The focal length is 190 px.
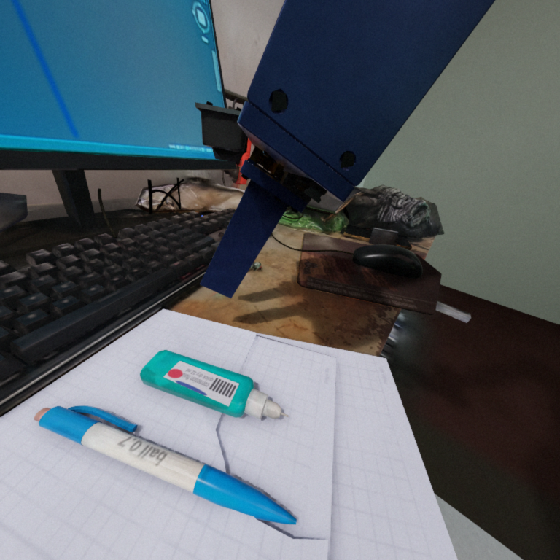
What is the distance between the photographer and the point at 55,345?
136 mm

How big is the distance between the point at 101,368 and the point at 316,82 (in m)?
0.201

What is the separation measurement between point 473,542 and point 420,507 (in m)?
0.522

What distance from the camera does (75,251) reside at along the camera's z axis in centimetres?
21.2

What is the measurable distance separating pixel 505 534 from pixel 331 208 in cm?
113.0

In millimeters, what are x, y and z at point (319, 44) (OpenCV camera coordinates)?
(10, -61, 49)

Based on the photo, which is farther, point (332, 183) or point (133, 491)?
point (133, 491)

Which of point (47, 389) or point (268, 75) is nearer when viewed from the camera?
point (268, 75)

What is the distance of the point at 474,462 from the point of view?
2.425ft

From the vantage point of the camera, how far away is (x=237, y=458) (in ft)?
0.341

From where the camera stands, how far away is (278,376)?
0.476 feet

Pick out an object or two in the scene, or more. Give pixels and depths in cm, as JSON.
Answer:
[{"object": "black computer mouse", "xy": [397, 265], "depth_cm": 30.8}]

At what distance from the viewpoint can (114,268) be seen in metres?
0.198

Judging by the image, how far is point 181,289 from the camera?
0.215 m

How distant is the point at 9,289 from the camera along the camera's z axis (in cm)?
15.4

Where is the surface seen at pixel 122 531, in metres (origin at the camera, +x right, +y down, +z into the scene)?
(-0.066, 0.106, 0.081)

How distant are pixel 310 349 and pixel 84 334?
0.604ft

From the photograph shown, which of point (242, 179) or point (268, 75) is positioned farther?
point (242, 179)
